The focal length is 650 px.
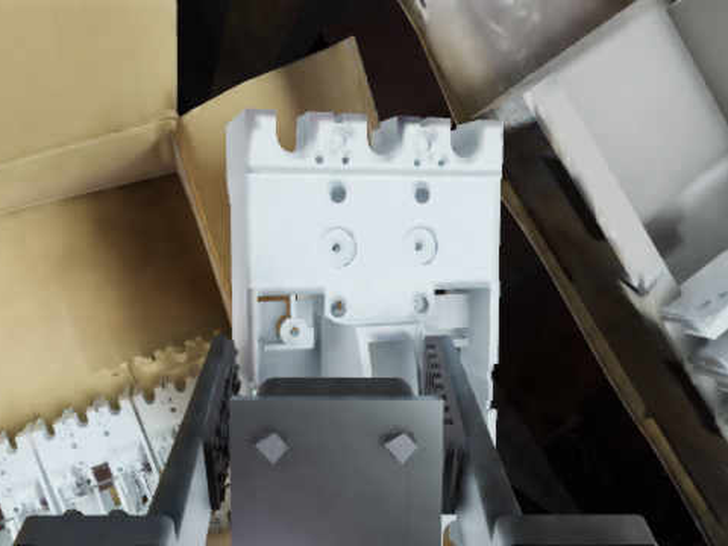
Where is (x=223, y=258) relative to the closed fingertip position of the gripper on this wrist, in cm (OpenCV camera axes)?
(-7.4, -3.5, 19.8)

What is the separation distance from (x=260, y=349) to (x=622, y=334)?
151 mm

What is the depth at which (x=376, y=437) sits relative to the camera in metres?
0.082

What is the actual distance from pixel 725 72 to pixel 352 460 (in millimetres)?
263

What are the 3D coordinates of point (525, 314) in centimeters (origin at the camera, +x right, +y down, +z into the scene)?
(18.8, 4.9, 76.4)

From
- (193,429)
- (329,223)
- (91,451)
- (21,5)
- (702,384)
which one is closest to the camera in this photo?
(193,429)

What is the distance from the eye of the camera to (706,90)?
28.3cm

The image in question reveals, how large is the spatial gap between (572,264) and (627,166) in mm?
50

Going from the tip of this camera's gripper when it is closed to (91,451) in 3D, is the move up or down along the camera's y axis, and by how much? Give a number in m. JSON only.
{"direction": "down", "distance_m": 0.110}

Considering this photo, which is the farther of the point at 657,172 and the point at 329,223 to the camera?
the point at 657,172

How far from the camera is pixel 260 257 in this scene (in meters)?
0.167

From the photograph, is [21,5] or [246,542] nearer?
[246,542]

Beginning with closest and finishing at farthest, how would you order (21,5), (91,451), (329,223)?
(329,223) < (21,5) < (91,451)

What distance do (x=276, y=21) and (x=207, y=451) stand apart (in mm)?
402

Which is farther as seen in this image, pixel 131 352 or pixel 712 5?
pixel 131 352

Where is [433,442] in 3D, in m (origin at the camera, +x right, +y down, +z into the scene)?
(0.009, 0.021, 0.082)

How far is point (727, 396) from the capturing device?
24.7 centimetres

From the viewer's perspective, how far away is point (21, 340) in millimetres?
508

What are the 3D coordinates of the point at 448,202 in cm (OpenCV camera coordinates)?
(2.4, -2.0, 18.5)

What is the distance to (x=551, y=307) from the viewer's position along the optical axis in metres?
0.773

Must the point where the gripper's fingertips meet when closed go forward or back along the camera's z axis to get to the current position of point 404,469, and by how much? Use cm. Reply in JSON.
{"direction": "back", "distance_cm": 9.4}

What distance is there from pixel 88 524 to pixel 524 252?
598 mm

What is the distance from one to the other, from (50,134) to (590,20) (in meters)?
0.289

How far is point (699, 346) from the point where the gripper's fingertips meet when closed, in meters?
0.147

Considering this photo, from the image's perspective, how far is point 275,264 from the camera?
169 mm

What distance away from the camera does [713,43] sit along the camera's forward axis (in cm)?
26.8

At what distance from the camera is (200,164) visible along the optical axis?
0.367 meters
